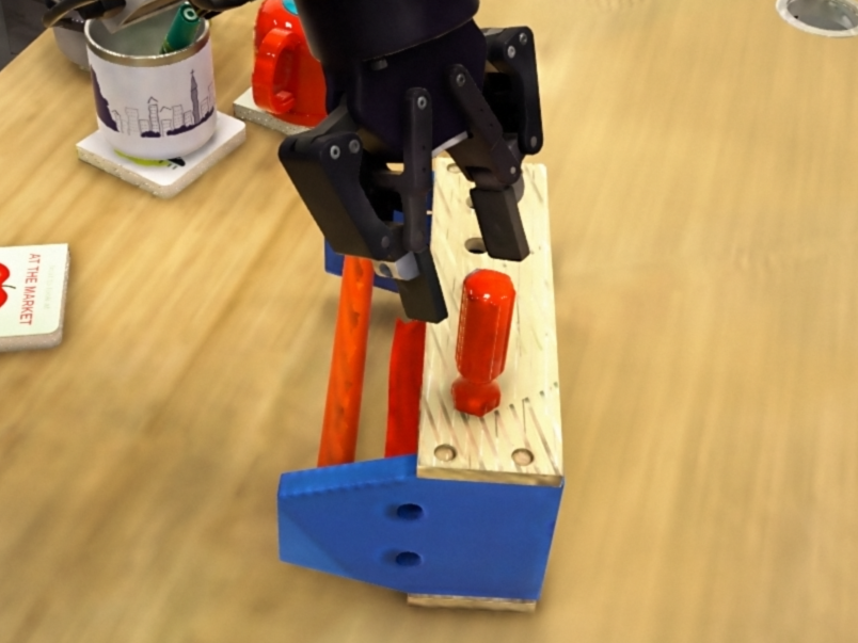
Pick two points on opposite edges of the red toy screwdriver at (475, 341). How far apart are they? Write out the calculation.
True size ≈ 2.5 cm
Opposite edges: (456, 339), (507, 346)
Size in pixels = √((507 − 456)² + (346 − 339)²) = 51 px
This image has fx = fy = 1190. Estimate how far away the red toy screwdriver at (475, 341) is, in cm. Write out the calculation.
Distance = focal length × true size ÷ size in pixels = 1190 × 2.5 ÷ 51 = 58.3 cm
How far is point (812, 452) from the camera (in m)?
0.746
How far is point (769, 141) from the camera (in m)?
0.996
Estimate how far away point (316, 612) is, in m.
0.641
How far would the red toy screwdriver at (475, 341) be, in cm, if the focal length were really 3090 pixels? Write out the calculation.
Distance = focal length × true size ÷ size in pixels = 3090 × 2.5 ÷ 51 = 151.5 cm
